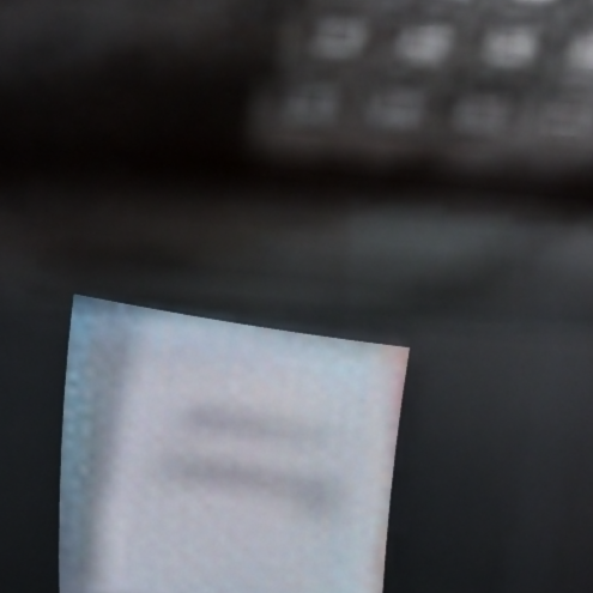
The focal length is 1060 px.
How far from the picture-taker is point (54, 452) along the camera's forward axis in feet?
0.53

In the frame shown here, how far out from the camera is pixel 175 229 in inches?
6.25

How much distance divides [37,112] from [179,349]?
4.1 centimetres

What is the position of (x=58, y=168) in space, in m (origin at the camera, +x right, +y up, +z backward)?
(-0.036, 0.019, -0.158)

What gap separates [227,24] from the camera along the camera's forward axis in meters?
0.16

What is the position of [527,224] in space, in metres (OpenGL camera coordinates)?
(0.035, 0.011, -0.158)

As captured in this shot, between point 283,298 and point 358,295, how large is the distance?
0.037 ft

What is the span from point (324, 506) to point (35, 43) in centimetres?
8.1

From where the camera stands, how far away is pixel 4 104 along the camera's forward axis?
15.8 centimetres

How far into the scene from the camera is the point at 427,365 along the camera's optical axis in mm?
160

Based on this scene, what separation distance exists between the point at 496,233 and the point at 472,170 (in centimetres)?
1.0

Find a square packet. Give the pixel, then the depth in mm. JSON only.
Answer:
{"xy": [240, 445], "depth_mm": 158}

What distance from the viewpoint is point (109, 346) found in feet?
0.52

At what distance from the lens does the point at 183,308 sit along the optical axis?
0.523 feet

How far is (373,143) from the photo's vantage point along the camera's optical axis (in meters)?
0.16
